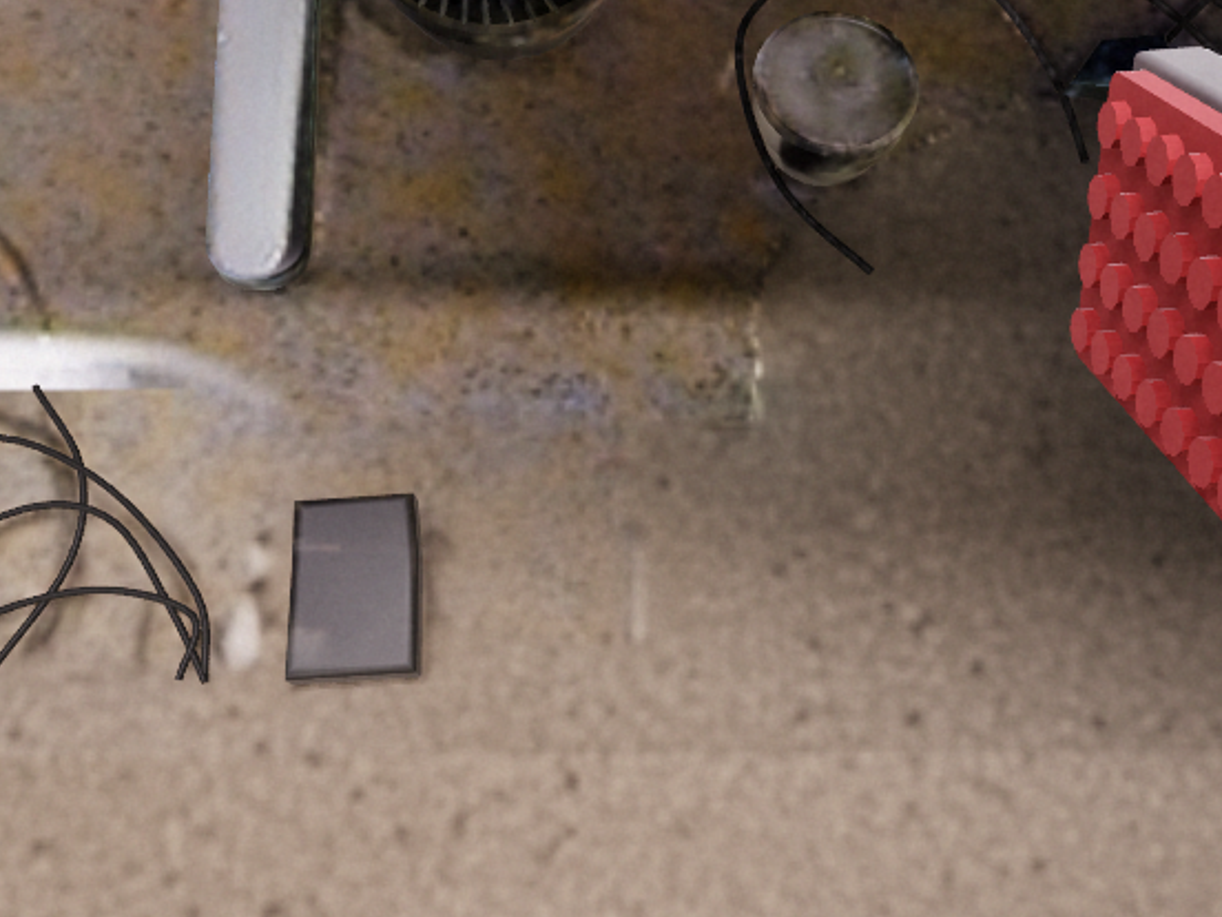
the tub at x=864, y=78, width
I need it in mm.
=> 118 millimeters wide.
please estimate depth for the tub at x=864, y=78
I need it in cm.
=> Estimated at 95.3 centimeters.
